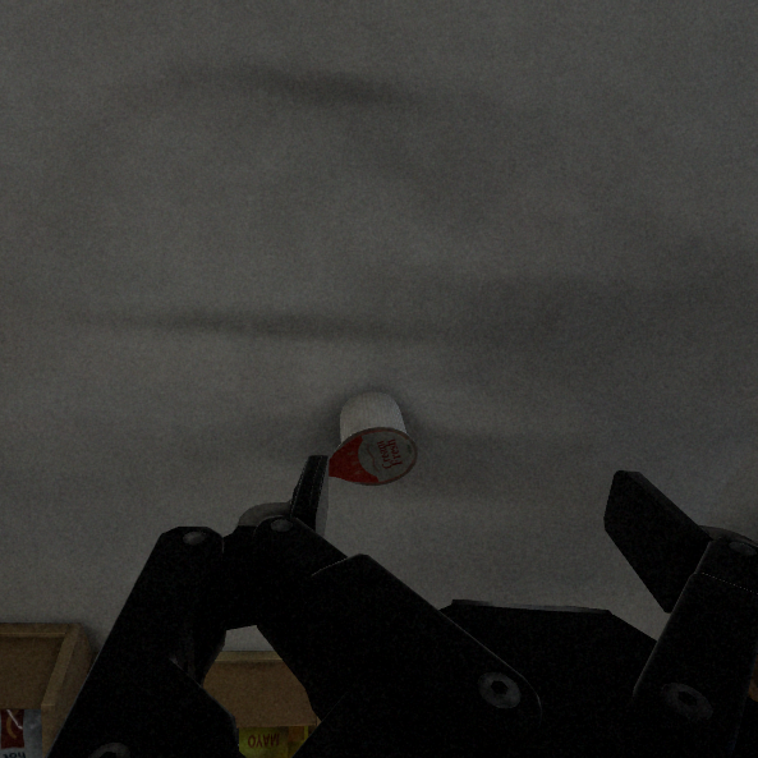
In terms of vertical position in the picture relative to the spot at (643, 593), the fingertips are further up.
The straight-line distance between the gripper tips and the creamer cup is 4.8 cm.
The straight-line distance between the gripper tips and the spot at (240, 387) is 10.5 cm.
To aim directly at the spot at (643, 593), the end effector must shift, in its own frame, down.
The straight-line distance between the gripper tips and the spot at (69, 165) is 16.0 cm.
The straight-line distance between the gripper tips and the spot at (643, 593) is 28.5 cm.
